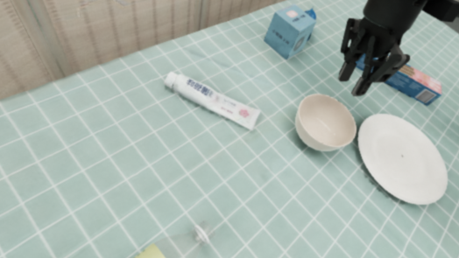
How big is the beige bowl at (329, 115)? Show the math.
Physical size ~ 12.0 cm
Opposite edges: (296, 113), (355, 133)
Size in the image = sqrt((355 - 296)**2 + (133 - 113)**2) = 62 px
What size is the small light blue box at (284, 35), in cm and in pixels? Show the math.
Physical size ~ 10.8 cm
Opposite edges: (273, 49), (304, 11)
Size in the image = sqrt((304 - 273)**2 + (49 - 11)**2) = 49 px
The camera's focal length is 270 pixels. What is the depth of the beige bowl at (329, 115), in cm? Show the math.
Distance from the camera = focal length * physical size / size in the image = 270 * 12.0 / 62 = 52.3 cm
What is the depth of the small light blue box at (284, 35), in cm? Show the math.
Distance from the camera = focal length * physical size / size in the image = 270 * 10.8 / 49 = 59.5 cm
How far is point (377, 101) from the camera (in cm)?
65.3
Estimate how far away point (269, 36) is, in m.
0.634
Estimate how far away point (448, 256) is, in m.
0.478
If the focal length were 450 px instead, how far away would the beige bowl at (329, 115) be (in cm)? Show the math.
Distance from the camera = focal length * physical size / size in the image = 450 * 12.0 / 62 = 87.1 cm
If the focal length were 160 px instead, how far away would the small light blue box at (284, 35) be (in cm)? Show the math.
Distance from the camera = focal length * physical size / size in the image = 160 * 10.8 / 49 = 35.3 cm
